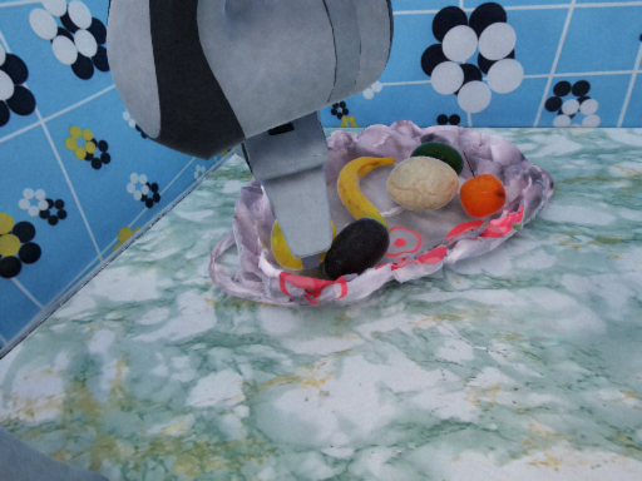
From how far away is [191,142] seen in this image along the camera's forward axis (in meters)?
0.227

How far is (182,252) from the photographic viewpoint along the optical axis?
0.544m

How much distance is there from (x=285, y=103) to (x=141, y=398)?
0.964 feet

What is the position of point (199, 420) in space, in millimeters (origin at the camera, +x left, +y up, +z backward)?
(101, -151, -343)

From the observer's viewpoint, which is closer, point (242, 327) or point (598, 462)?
point (598, 462)

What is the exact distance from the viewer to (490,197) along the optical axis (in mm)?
466

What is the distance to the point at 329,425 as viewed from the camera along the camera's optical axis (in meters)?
0.322

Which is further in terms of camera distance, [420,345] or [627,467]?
[420,345]

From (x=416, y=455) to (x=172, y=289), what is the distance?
1.066 feet

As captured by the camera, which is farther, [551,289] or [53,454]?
[551,289]

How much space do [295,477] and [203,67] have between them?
27.5cm

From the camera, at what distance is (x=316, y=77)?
0.243 meters

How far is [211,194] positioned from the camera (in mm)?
661

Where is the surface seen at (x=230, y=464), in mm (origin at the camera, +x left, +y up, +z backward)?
(69, -169, -310)

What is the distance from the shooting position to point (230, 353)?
1.295 ft

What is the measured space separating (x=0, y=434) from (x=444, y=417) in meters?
0.281

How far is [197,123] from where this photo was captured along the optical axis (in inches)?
8.41
